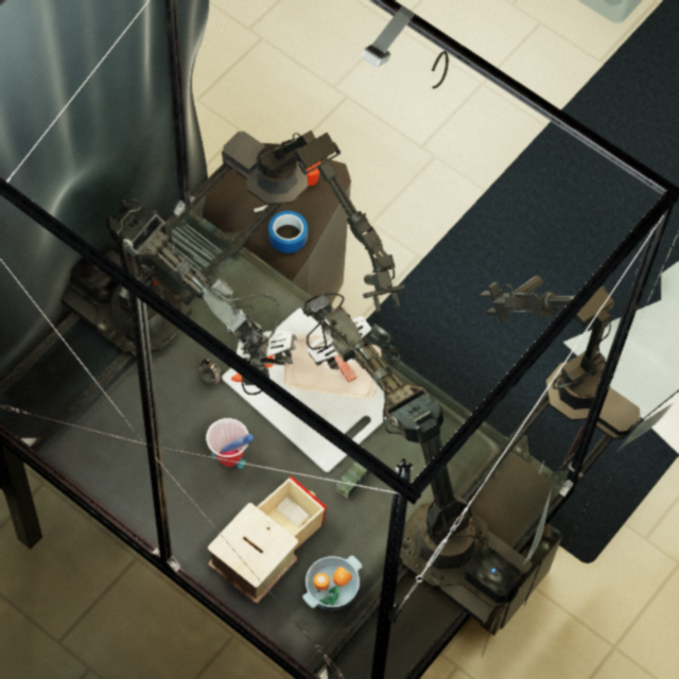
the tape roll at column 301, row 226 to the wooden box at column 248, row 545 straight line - 1.0 metres
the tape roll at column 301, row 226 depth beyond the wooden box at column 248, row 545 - 0.7 metres
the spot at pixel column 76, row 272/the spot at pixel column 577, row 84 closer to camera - the spot at pixel column 76, row 272
